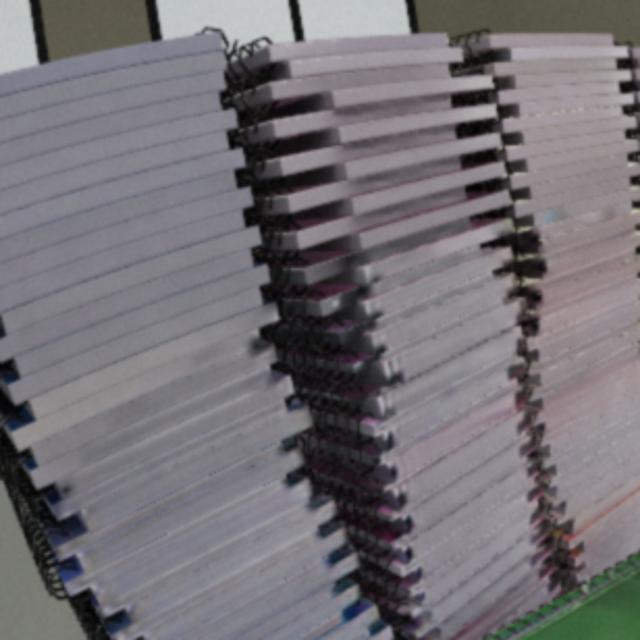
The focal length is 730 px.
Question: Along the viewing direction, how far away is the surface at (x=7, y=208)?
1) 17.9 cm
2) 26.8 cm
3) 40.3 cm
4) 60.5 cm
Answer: 1

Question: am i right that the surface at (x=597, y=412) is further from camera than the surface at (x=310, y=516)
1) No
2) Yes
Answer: 2

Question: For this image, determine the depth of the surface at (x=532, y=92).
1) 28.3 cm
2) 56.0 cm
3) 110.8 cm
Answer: 1

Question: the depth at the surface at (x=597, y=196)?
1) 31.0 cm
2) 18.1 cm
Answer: 1

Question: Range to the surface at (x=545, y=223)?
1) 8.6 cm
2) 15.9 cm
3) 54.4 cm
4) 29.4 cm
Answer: 4

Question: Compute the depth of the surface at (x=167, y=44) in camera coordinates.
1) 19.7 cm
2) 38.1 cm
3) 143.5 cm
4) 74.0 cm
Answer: 1

